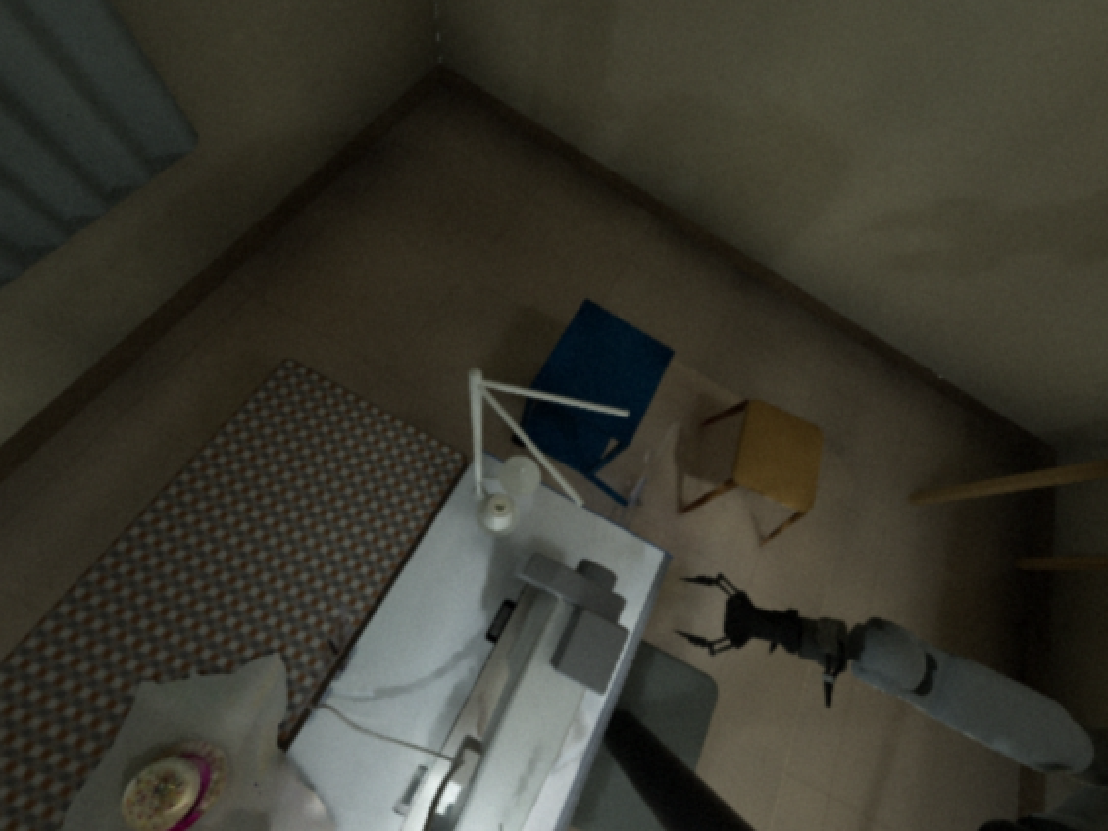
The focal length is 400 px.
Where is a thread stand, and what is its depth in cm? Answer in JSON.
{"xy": [512, 475], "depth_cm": 77.1}
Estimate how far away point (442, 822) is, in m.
0.610
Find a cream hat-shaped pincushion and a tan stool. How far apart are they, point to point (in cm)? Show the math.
Cream hat-shaped pincushion: pixel (193, 775), depth ≈ 61.1 cm
Tan stool: pixel (767, 443), depth ≈ 151.3 cm
Offset across the image ≈ 142.0 cm
Depth offset = 151.3 - 61.1 = 90.2 cm
Straight-line distance = √(offset across the image² + depth offset²) = √(142.0² + 90.2²) = 168.2 cm
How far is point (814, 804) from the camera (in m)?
1.621
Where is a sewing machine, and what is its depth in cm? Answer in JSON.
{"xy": [554, 661], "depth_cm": 60.9}
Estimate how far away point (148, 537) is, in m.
0.745
